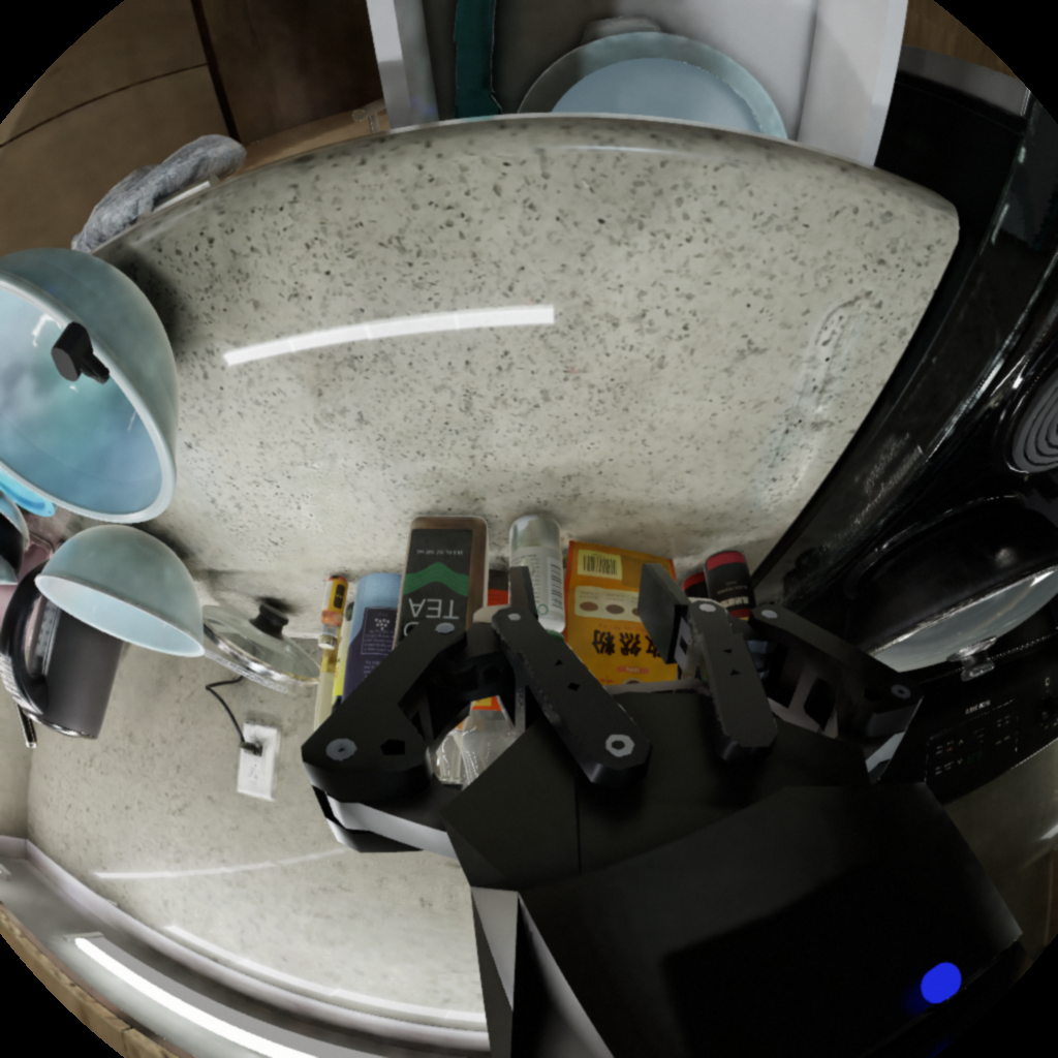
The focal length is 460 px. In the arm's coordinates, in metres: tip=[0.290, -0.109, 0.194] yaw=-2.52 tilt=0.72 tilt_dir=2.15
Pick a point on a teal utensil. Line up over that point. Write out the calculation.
Teal utensil: at (473, 68)
Going straight down, the gripper lands at: (566, 373)
Offset right in the image ≈ -0.058 m
Offset up in the image ≈ 0.149 m
Image right, in the arm's axes = (cos(yaw), sin(yaw)) = (cos(-2.52), sin(-2.52)) = (-0.813, -0.582)
Image up, in the arm's axes = (-sin(yaw), cos(yaw)) = (0.582, -0.813)
Move = offset right · image right + offset up · image up = -0.058 · (-0.813, -0.582) + 0.149 · (0.582, -0.813) = (0.134, -0.087) m
Target = tip + move = (0.290, -0.109) + (0.134, -0.087) = (0.424, -0.196) m
Length of the move = √(0.134² + (-0.087)²) = 0.160 m
Already lined up (within 0.02 m)? 0.160 ≥ 0.02, so no
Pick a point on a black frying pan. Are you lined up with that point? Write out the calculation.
Black frying pan: at (924, 592)
Going straight down, the gripper lands at: (566, 373)
Offset right in the image ≈ 0.279 m
Offset up in the image ≈ -0.068 m
Image right, in the arm's axes = (cos(yaw), sin(yaw)) = (cos(-2.52), sin(-2.52)) = (-0.813, -0.582)
Image up, in the arm's axes = (-sin(yaw), cos(yaw)) = (0.582, -0.813)
Move = offset right · image right + offset up · image up = 0.279 · (-0.813, -0.582) + (-0.068) · (0.582, -0.813) = (-0.266, -0.107) m
Target = tip + move = (0.290, -0.109) + (-0.266, -0.107) = (0.024, -0.216) m
Length of the move = √((-0.266)² + (-0.107)²) = 0.287 m
Lined up (within 0.02 m)? 0.287 ≥ 0.02, so no
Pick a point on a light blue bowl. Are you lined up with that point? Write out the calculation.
Light blue bowl: at (89, 585)
Going straight down, the gripper lands at: (566, 373)
Offset right in the image ≈ -0.399 m
Offset up in the image ≈ -0.117 m
Image right, in the arm's axes = (cos(yaw), sin(yaw)) = (cos(-2.52), sin(-2.52)) = (-0.813, -0.582)
Image up, in the arm's axes = (-sin(yaw), cos(yaw)) = (0.582, -0.813)
Move = offset right · image right + offset up · image up = -0.399 · (-0.813, -0.582) + (-0.117) · (0.582, -0.813) = (0.256, 0.327) m
Target = tip + move = (0.290, -0.109) + (0.256, 0.327) = (0.546, 0.218) m
Length of the move = √(0.256² + 0.327²) = 0.415 m
Lined up (within 0.02 m)? 0.415 ≥ 0.02, so no
